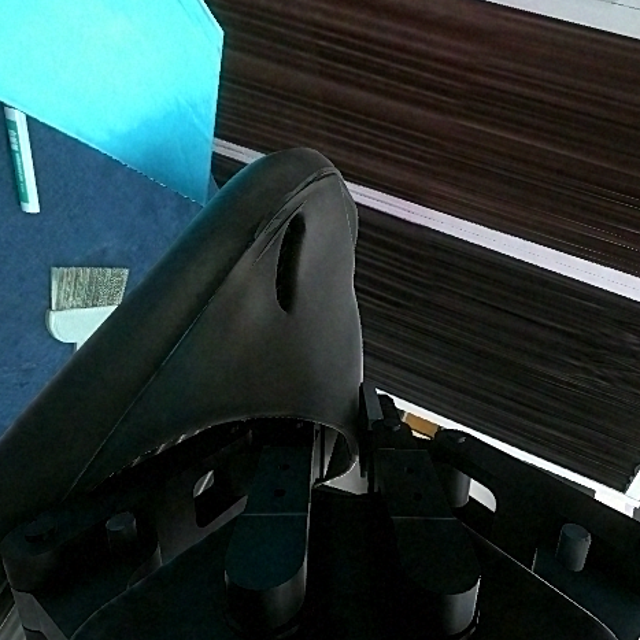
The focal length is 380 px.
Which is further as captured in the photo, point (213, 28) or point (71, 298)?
point (71, 298)

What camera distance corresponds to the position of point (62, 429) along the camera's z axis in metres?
0.08

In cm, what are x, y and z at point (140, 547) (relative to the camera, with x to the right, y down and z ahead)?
(-3.7, 4.7, 7.4)

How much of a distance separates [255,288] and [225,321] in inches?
0.61

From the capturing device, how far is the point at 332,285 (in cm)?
15.1

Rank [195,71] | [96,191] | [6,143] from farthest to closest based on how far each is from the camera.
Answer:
[96,191], [6,143], [195,71]

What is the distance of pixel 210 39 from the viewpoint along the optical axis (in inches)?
8.24

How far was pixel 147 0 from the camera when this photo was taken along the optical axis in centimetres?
16.6

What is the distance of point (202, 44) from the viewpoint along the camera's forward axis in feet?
0.67

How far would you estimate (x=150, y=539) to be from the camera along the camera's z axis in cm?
7.7

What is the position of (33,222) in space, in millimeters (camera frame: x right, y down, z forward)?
(-327, -107, 468)

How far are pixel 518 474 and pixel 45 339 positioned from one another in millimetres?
606

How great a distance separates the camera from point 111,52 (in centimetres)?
15.2

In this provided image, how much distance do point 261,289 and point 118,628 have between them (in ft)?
0.28

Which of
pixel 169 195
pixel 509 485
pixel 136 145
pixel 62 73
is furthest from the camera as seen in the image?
pixel 169 195

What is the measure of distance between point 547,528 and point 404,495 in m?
0.03

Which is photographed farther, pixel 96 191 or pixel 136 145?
pixel 96 191

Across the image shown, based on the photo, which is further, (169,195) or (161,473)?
(169,195)

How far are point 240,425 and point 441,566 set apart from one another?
0.240 feet

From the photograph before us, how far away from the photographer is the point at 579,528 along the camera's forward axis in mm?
68

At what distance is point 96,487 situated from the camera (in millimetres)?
83

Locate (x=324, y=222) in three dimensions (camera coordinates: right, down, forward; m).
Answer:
(0.002, -0.037, 0.151)

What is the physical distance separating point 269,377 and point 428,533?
0.192 feet
